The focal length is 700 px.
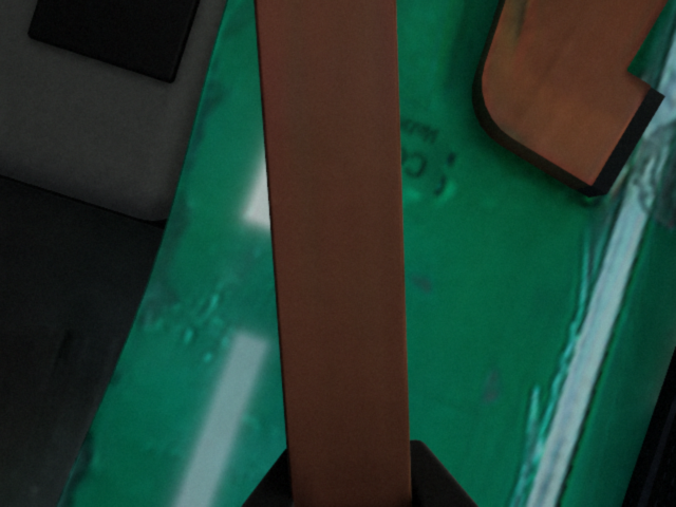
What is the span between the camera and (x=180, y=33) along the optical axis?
69.0 cm

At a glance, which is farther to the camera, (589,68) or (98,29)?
(98,29)

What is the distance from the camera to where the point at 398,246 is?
81mm

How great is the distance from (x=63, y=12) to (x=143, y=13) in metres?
0.077

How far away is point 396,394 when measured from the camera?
8.5 centimetres

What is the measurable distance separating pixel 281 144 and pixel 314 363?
0.086 ft

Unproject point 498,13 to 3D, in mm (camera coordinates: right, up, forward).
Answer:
(52, 78, 227)

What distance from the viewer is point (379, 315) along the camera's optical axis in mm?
82

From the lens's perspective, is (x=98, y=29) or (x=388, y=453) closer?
(x=388, y=453)

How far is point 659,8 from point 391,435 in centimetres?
19.2

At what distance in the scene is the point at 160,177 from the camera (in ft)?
2.300

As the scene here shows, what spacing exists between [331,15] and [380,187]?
0.019m

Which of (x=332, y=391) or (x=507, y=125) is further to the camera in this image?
(x=507, y=125)

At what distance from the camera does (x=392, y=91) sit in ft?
0.251

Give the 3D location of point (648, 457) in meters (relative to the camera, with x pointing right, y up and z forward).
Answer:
(0.102, -0.067, 0.230)

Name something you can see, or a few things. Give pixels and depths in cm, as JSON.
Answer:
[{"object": "wooden block", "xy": [313, 112], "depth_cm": 7.7}]

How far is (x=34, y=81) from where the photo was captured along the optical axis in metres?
0.693

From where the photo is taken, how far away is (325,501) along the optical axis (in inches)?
3.47
